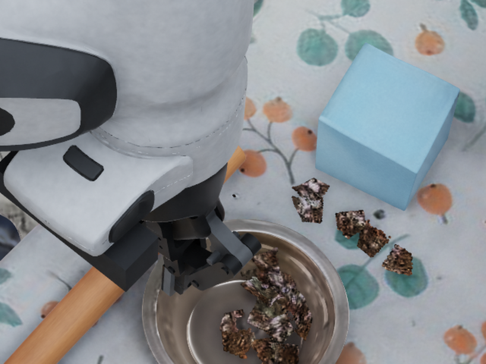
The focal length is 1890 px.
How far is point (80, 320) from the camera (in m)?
1.253
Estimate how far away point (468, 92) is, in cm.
137.1
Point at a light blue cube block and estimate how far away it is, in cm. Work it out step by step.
Location: (383, 130)
Edge pixels: (354, 187), (413, 66)
Apparent size = sqrt((413 - 354)**2 + (187 - 66)**2) = 135 px
True size ~ 9.6 cm
Depth = focal length * true size / apparent size = 1890 * 9.6 / 135 = 134.4 cm
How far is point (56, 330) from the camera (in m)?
1.246
